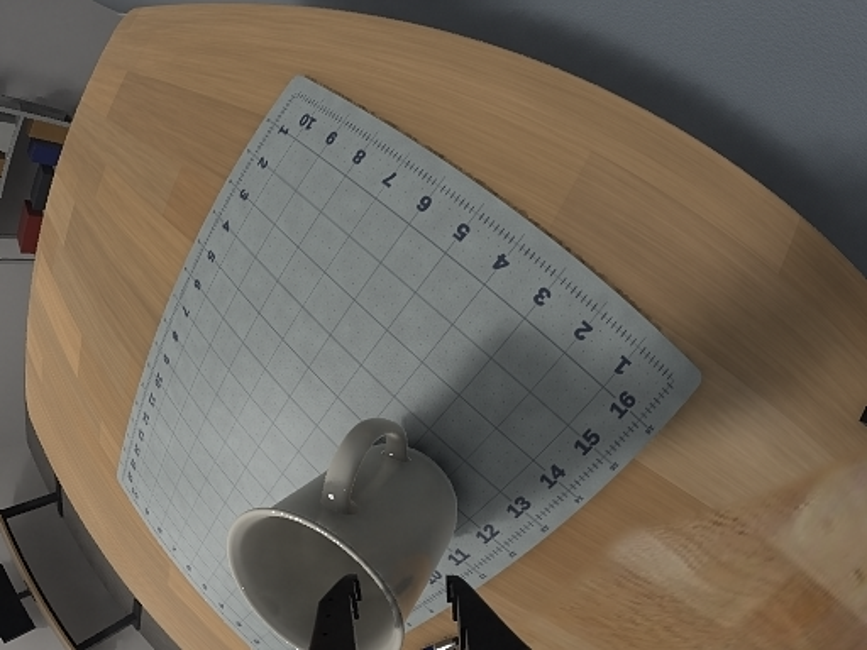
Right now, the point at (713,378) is 16.7 centimetres from the gripper tips.
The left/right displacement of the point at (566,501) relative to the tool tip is 7.7 centimetres right.
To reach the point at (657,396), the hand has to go right.
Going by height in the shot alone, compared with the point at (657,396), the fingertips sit lower.
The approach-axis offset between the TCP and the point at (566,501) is 4.6 centimetres.
